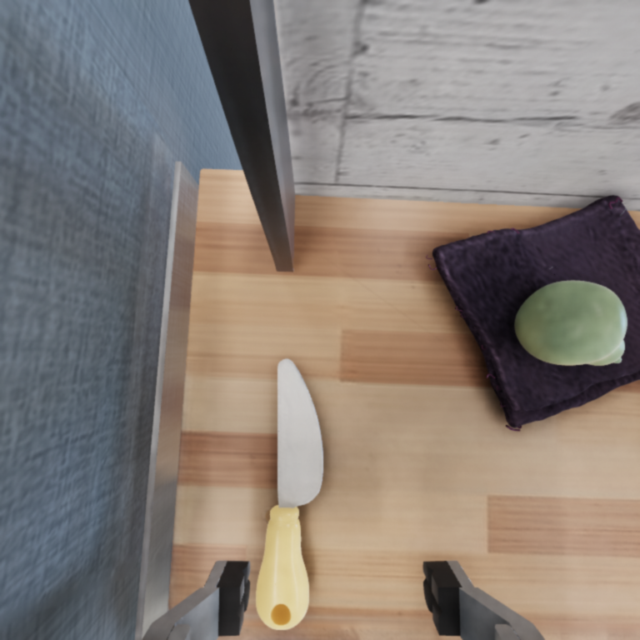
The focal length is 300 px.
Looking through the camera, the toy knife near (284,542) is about 0.150 m away.
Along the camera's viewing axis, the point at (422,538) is 0.165 m out.
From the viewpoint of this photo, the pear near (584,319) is 0.123 m away.
